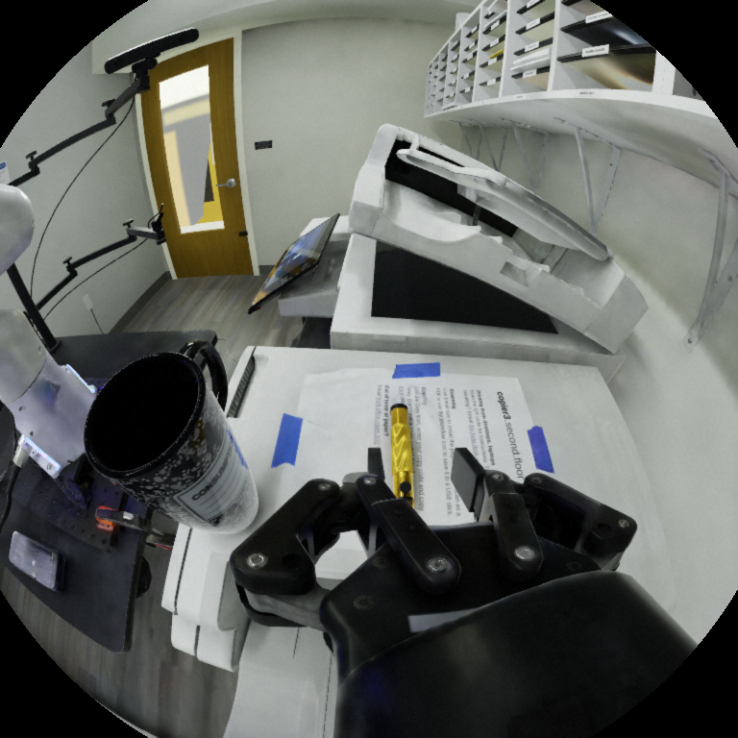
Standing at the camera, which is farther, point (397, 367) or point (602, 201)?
point (602, 201)

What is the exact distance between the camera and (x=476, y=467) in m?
0.134

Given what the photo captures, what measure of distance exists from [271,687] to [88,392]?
1.637ft

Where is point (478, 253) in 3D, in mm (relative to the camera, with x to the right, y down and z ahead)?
(124, -132, 304)

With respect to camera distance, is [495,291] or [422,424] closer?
[422,424]

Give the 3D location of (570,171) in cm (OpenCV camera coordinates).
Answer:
(60.5, -59.4, 60.4)

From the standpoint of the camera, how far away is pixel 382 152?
46.5 cm

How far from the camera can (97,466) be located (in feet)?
0.324

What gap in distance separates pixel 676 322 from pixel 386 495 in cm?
62.7

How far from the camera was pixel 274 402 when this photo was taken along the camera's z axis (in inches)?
12.97

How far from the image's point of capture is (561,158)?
62.8cm

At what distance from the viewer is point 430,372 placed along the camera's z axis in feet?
1.214

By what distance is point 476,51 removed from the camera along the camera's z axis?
484 millimetres

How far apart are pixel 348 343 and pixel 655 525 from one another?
1.612ft

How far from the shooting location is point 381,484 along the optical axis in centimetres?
11.3

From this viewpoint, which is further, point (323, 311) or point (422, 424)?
point (323, 311)

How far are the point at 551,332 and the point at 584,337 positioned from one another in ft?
0.255
